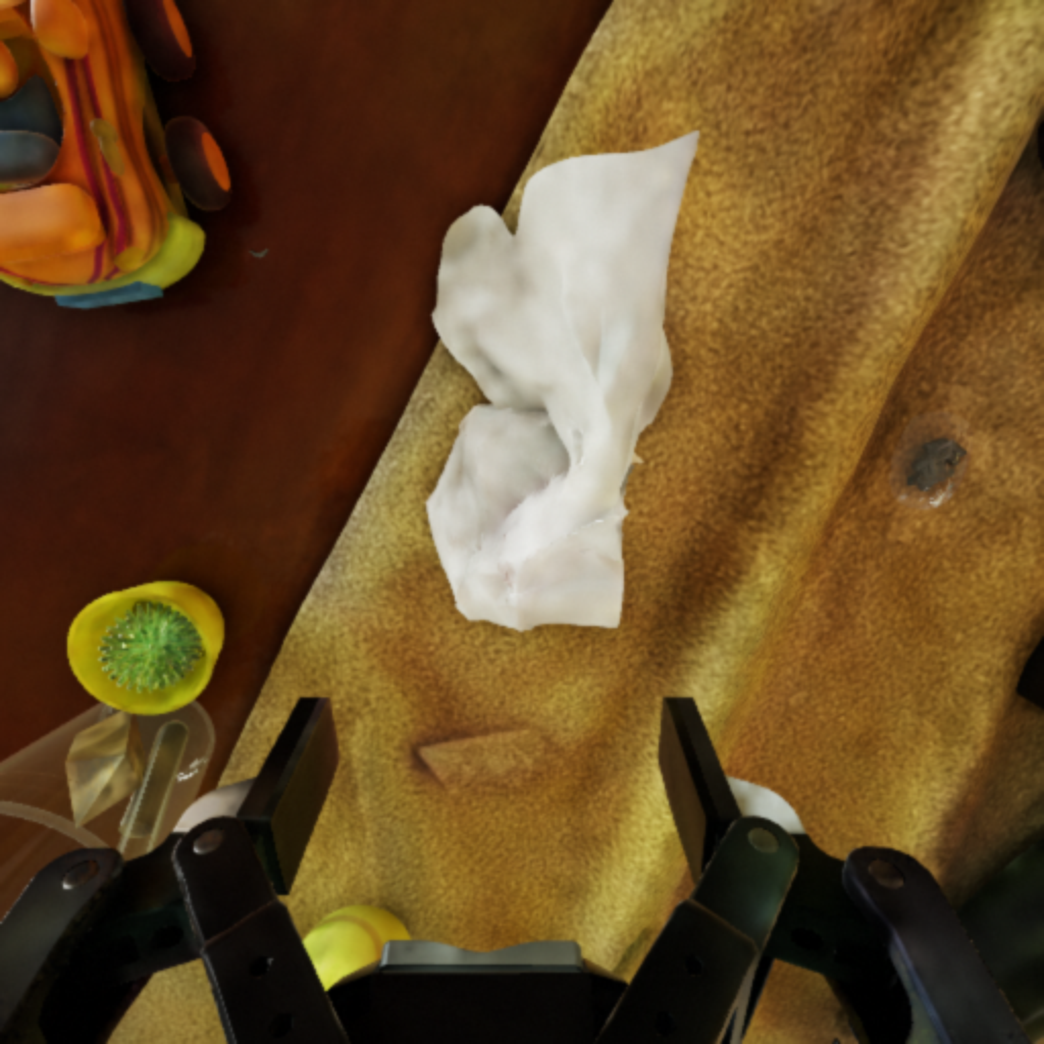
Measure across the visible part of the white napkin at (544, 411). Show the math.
True size ≈ 16.7 cm
Edges: (520, 631), (573, 157)
Size in the image = √((573 − 520)² + (631 − 157)²) = 477 px
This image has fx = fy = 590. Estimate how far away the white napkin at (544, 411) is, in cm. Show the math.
Depth = focal length × true size ÷ size in the image = 590 × 16.7 ÷ 477 = 20.7 cm
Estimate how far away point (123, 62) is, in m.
0.193
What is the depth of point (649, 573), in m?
0.274
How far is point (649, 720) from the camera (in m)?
0.287
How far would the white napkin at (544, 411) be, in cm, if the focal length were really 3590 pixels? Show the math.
Depth = focal length × true size ÷ size in the image = 3590 × 16.7 ÷ 477 = 125.7 cm
